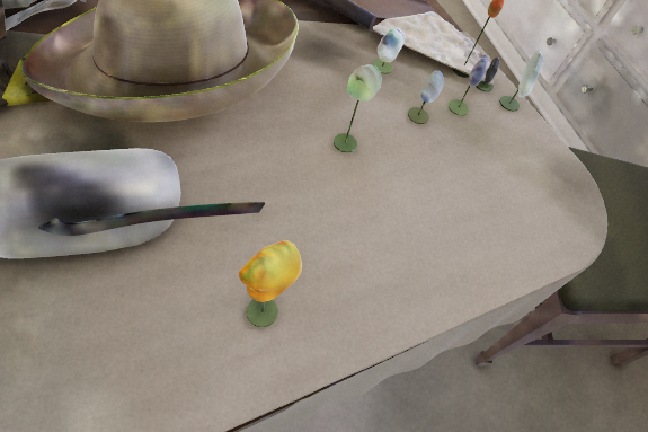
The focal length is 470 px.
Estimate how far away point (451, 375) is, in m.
1.271
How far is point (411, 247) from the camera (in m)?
0.556
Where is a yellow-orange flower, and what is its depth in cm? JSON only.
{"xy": [267, 276], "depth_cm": 37.0}
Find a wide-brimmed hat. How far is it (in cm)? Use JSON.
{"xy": [129, 41], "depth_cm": 51.3}
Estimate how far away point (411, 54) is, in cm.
76.4
